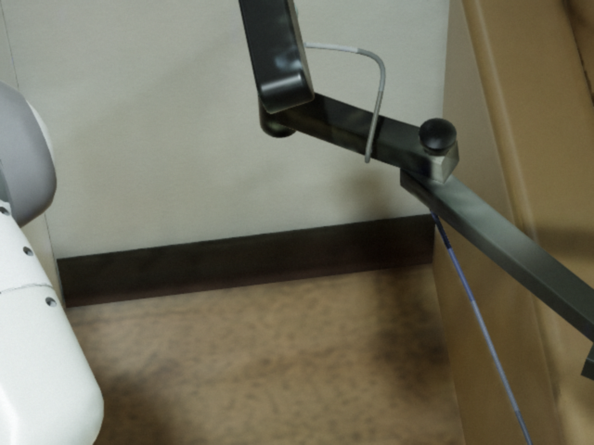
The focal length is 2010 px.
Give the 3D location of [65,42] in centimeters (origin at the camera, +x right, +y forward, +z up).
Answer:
(-25.8, 223.0, 20.1)

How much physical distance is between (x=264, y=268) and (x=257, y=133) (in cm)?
28.3

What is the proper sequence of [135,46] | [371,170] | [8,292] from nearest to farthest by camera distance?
[8,292], [135,46], [371,170]

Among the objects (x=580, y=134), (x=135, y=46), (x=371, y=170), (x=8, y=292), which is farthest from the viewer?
(x=371, y=170)

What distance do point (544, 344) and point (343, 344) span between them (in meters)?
0.827

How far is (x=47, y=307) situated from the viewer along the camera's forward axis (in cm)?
118.5

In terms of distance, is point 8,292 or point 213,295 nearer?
point 8,292

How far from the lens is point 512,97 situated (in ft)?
6.377

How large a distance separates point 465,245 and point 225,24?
364 millimetres

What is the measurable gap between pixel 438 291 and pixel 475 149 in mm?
454

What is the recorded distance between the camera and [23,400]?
114.6 cm

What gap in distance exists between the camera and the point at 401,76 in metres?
2.358

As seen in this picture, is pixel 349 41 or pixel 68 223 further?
pixel 68 223

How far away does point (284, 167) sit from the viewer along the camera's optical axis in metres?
2.471

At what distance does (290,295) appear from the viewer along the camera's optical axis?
2.647 m

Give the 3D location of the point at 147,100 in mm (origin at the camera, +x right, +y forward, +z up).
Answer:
(-174, 2332, 142)

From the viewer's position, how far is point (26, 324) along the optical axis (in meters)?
1.165

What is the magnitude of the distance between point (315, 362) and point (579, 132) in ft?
2.497

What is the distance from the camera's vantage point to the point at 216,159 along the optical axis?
2.441 meters

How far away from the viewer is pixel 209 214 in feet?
8.302

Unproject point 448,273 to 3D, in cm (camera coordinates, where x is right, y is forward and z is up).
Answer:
(17.9, 237.1, -6.0)

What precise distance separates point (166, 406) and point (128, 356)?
9.2cm

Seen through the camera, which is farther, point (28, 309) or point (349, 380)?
point (349, 380)
